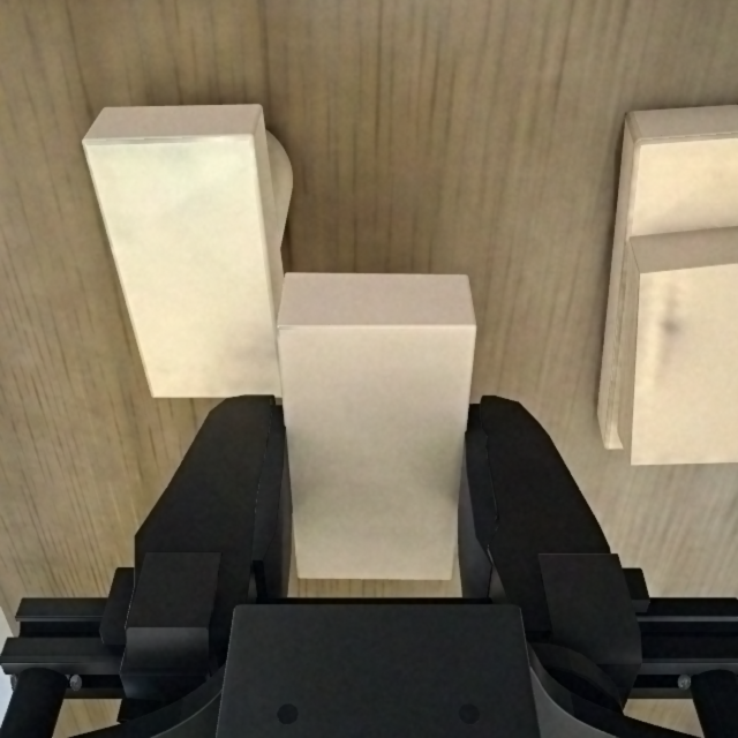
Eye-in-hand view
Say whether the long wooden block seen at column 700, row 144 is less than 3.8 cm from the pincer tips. No.
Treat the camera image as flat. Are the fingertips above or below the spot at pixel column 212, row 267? Below.
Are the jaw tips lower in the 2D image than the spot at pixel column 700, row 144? Yes.
